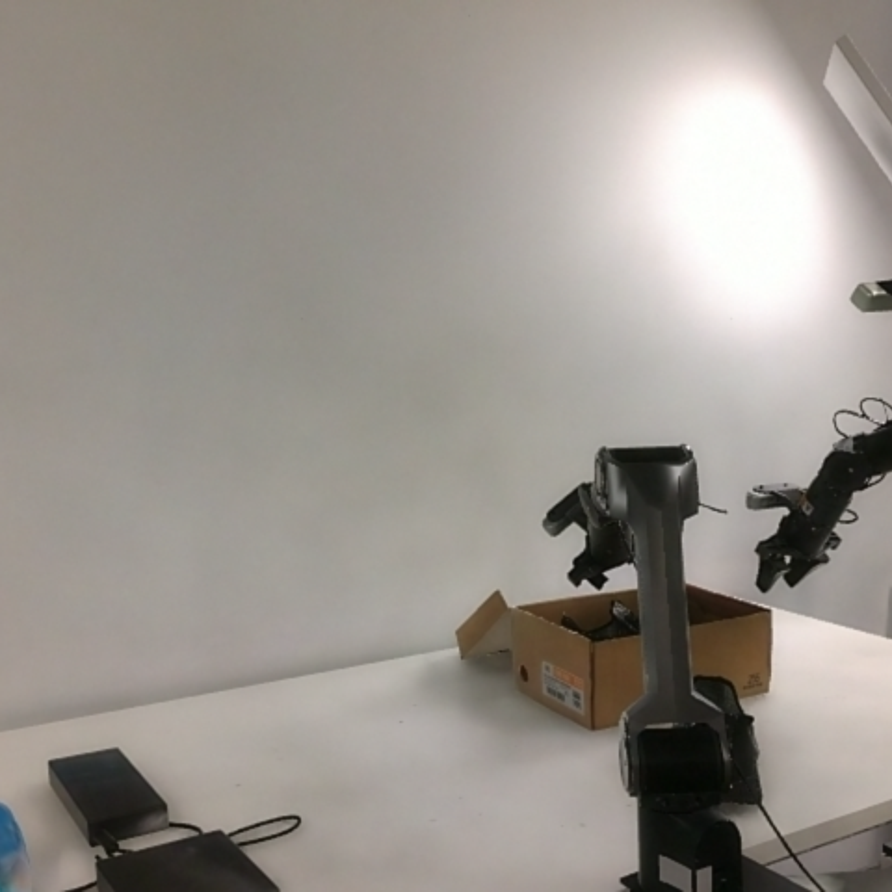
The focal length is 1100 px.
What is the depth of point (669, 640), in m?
1.029
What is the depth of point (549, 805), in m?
1.253
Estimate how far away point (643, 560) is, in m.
1.053
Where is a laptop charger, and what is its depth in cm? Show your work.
Pixel: (104, 775)
Edges: (63, 805), (150, 785)
Span in pixels = √((150 − 63)² + (805 − 785)²) = 89 px
True span ≈ 10.0 cm
Depth = focal length × true span ÷ span in pixels = 1100 × 10.0 ÷ 89 = 123.6 cm
